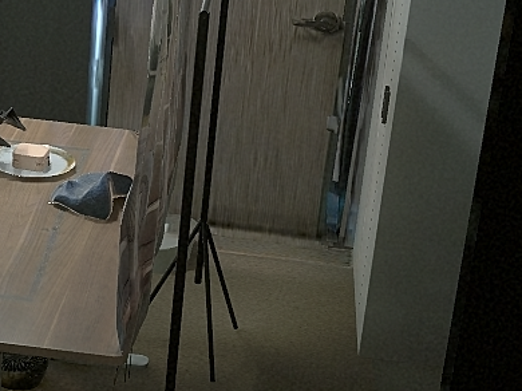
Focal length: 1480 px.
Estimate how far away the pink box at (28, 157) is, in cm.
452.0
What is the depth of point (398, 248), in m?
5.148
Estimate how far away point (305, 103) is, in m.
5.933
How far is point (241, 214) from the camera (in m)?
6.150
